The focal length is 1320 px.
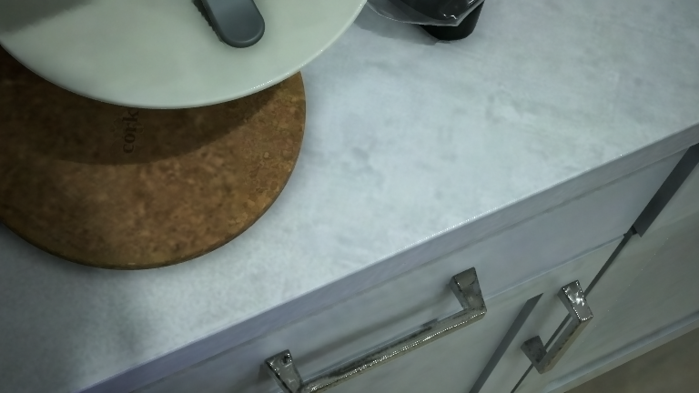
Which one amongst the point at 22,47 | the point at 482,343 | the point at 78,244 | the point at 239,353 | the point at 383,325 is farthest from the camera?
the point at 482,343

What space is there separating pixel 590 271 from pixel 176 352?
1.488 feet

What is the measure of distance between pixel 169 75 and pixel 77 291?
0.14m

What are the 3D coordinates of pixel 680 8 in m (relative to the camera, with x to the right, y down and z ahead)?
(0.194, -0.110, 0.773)

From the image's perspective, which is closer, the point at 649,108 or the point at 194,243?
the point at 194,243

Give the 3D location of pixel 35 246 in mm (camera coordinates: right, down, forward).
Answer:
(-160, 25, 668)

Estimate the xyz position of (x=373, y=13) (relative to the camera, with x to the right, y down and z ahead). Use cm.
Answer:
(1.4, -10.5, 75.0)

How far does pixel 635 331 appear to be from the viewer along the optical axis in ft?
4.70

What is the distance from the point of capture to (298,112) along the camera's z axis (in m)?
0.71

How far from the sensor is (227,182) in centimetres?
68.6

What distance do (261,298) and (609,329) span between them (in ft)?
2.44

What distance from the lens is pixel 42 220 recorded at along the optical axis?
26.24 inches

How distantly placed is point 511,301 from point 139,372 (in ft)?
1.30

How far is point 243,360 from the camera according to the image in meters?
0.79

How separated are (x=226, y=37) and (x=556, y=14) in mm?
246

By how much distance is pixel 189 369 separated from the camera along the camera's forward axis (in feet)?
2.49

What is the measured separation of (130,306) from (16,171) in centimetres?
9.2

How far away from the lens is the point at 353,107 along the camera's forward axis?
0.72 meters

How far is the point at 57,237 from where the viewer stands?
2.177 ft

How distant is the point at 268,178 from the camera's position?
689 millimetres

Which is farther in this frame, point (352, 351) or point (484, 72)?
point (352, 351)

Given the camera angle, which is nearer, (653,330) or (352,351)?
(352,351)

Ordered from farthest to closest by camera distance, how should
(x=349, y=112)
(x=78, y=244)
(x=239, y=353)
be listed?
(x=239, y=353), (x=349, y=112), (x=78, y=244)
